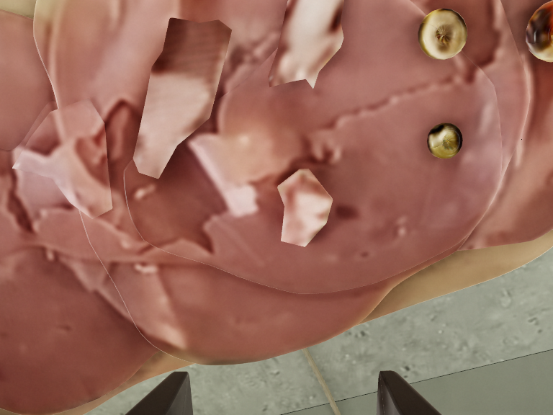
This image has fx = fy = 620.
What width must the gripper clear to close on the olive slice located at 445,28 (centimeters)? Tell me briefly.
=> Best guess: 1.5 cm.
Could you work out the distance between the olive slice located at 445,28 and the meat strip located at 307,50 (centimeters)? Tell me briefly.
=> About 4.2 cm, straight-line.
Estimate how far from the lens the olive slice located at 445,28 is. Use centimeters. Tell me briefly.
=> I'd say 18.7 cm.
